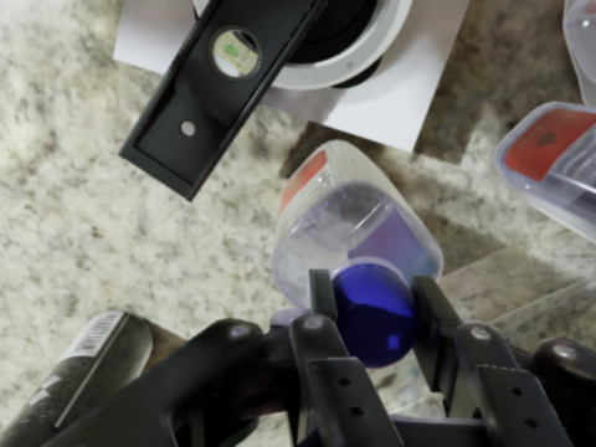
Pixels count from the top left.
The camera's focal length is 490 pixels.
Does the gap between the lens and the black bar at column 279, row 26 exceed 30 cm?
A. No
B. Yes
A
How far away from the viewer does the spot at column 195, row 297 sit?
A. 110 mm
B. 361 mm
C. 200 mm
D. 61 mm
B
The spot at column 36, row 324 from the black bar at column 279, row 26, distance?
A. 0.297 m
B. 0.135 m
A
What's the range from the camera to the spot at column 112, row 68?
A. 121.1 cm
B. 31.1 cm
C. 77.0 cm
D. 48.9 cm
B
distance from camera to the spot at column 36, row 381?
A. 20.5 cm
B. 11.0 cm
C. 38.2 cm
C
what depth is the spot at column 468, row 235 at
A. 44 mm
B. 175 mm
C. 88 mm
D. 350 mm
D
